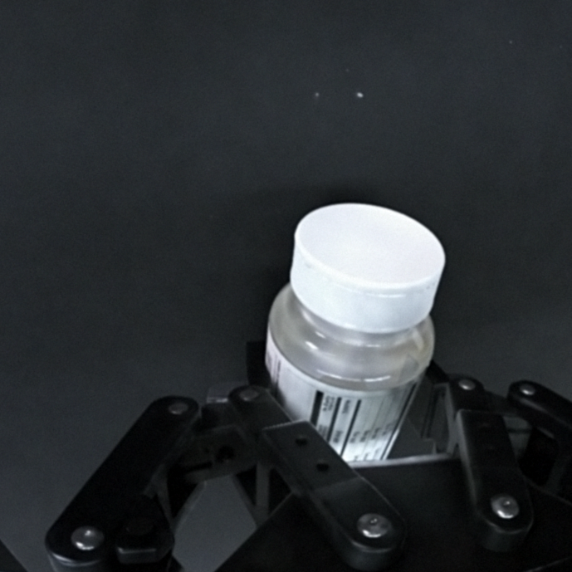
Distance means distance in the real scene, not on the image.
distance from the spot at pixel x=22, y=244 to the spot at pixel x=560, y=513	17cm.
depth of the spot at pixel x=22, y=86	12cm.
farther from camera (the spot at pixel x=108, y=562 vs the spot at pixel x=22, y=244)	The spot at pixel x=22, y=244.
distance camera to the spot at pixel x=31, y=290	16cm.
